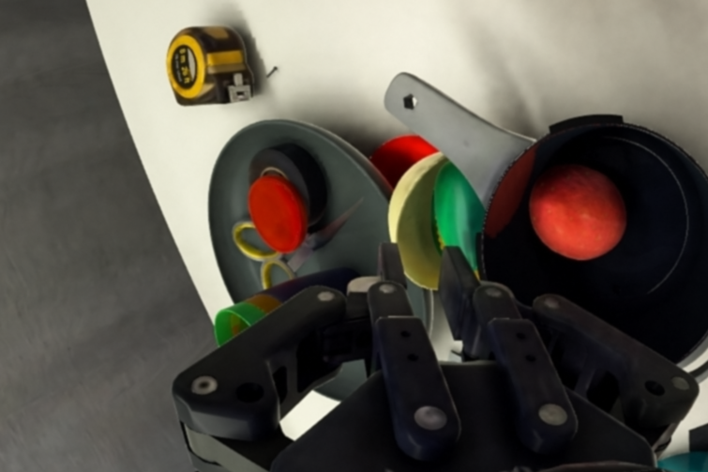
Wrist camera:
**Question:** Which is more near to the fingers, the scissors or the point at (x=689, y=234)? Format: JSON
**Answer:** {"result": "point at (x=689, y=234)"}

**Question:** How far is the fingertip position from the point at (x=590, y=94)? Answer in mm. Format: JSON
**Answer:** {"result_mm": 145}

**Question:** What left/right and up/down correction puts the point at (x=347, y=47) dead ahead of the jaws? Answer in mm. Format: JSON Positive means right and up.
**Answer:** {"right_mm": -31, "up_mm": 94}

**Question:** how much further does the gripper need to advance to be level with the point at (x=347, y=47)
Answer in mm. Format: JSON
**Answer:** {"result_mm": 163}

